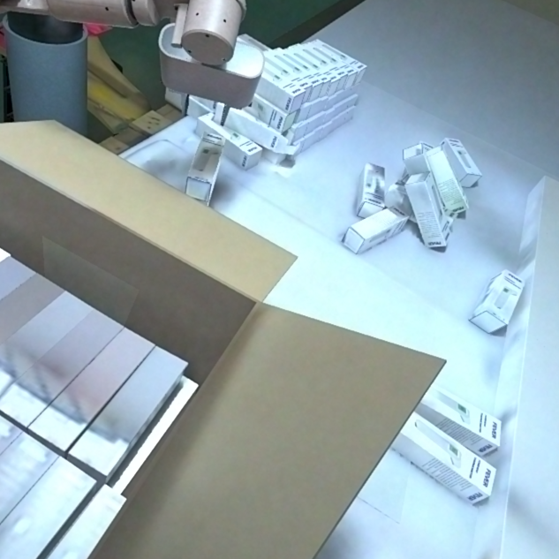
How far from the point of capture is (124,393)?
53.2 centimetres

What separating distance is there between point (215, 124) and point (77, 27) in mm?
376

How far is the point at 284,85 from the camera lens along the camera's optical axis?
1.012 meters

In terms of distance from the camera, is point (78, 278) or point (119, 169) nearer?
point (78, 278)

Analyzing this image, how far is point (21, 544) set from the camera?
0.418 m

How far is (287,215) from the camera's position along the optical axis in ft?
3.331

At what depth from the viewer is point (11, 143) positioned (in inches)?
23.41

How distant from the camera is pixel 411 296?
964mm

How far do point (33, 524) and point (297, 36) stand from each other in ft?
5.385

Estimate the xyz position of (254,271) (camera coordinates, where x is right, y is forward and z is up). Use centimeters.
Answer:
(-3.0, 58.4, 1.0)

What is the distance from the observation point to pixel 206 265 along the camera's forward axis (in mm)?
546

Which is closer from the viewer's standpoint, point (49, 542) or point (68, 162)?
point (49, 542)

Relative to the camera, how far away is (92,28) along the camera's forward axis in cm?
170.0

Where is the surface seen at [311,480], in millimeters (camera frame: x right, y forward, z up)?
(22, 341, -139)

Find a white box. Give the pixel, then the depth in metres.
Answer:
(281, 99), 1.015 metres

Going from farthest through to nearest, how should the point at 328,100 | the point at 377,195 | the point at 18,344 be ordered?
the point at 328,100 → the point at 377,195 → the point at 18,344

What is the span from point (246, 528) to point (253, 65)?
608 millimetres

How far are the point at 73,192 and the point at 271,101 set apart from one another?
589 mm
